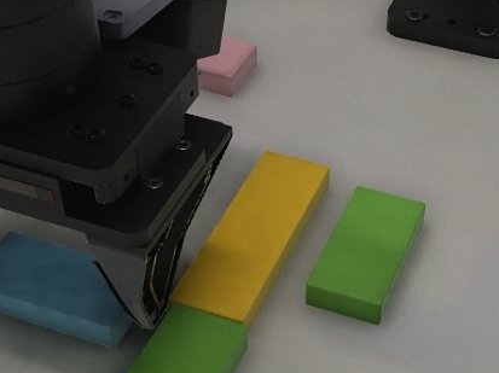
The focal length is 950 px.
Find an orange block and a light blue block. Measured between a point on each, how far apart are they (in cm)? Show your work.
Orange block: at (261, 225), depth ≈ 39.0 cm
Light blue block: at (35, 293), depth ≈ 36.0 cm
Difference across the image ≈ 8.8 cm
Depth difference = 39.0 - 36.0 = 3.0 cm
Straight-line distance = √(difference across the image² + depth difference²) = √(8.8² + 3.0²) = 9.3 cm
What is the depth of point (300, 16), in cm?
52.1
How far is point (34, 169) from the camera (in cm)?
28.1
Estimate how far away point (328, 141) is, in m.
0.448
